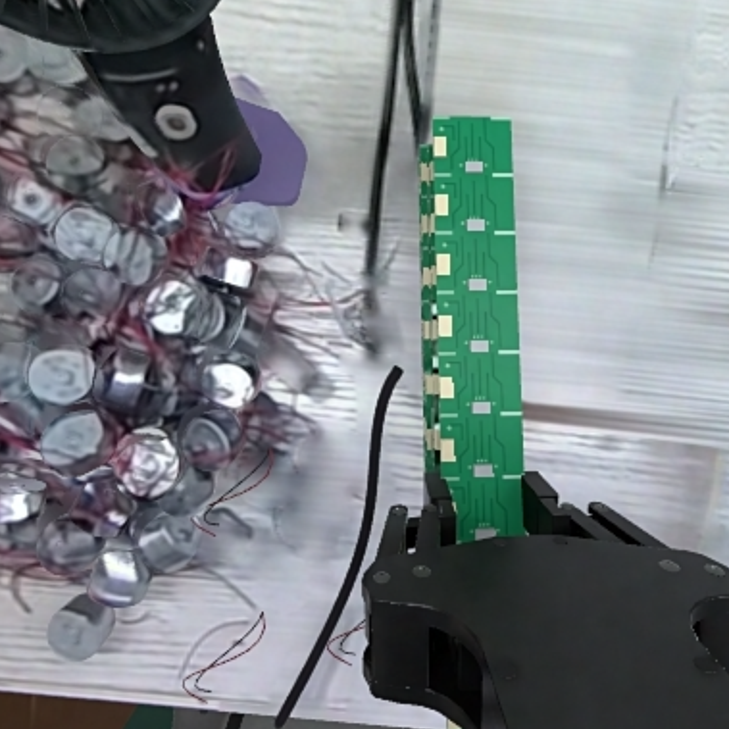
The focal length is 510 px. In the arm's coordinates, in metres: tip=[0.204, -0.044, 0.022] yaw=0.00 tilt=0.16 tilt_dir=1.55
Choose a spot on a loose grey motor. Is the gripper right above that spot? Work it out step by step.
Loose grey motor: at (124, 589)
Where the gripper would land: (473, 486)
Offset right in the picture ≈ -0.141 m
Offset up in the picture ≈ -0.042 m
Picture right, in the arm's axes = (cos(yaw), sin(yaw)) = (cos(0.00), sin(0.00)) = (1.000, 0.000)
Picture up, in the arm's axes = (-sin(yaw), cos(yaw)) = (0.000, 1.000)
Move = offset right · picture right + offset up · picture up = -0.141 · (1.000, 0.000) + (-0.042) · (0.000, 1.000) = (-0.141, -0.042) m
Goal = tip + move = (0.204, -0.044) + (-0.141, -0.042) = (0.063, -0.086) m
Length of the move = √((-0.141)² + (-0.042)²) = 0.147 m
Lined up (within 0.02 m)? 0.147 ≥ 0.02, so no
